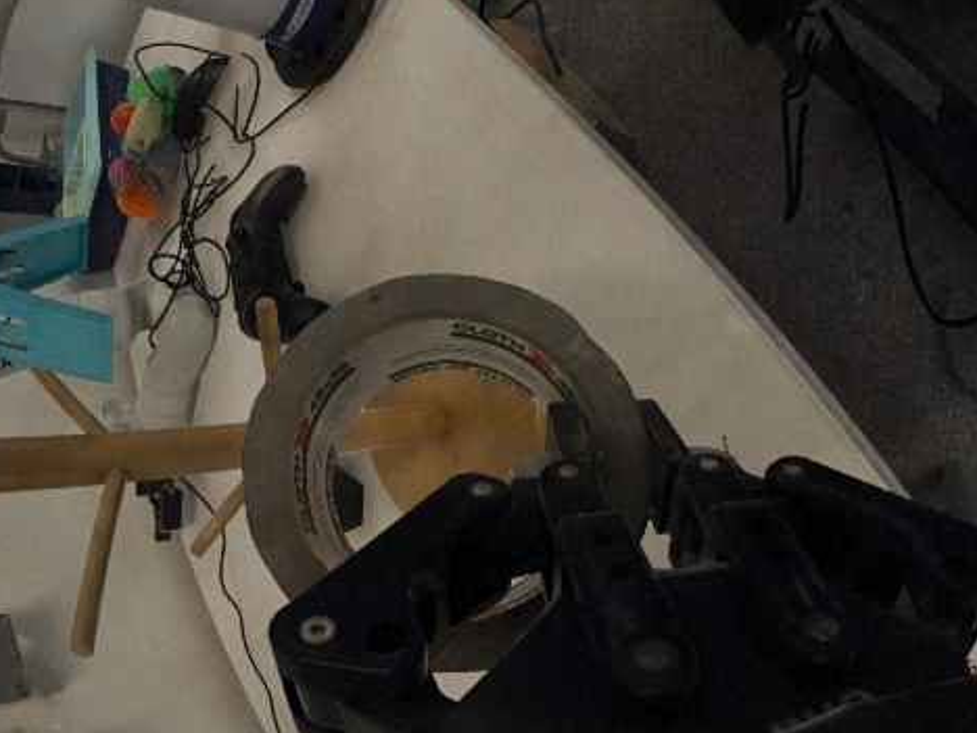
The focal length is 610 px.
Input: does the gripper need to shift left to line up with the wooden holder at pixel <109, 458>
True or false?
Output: True.
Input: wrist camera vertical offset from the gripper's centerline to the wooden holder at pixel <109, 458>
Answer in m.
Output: Estimate: 0.039 m down.
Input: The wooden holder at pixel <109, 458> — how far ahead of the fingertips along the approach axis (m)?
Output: About 0.044 m along the axis.
